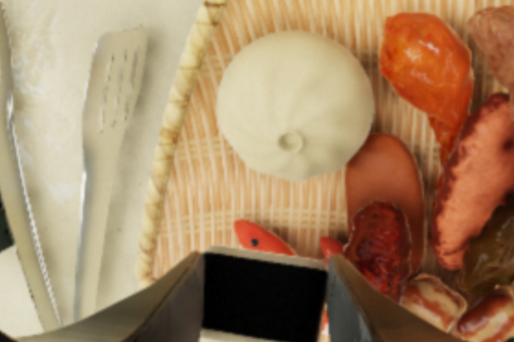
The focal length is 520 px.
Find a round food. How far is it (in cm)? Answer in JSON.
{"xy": [298, 105], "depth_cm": 16.6}
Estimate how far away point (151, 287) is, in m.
0.109
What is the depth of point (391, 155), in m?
0.192
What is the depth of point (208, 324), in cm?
14.4
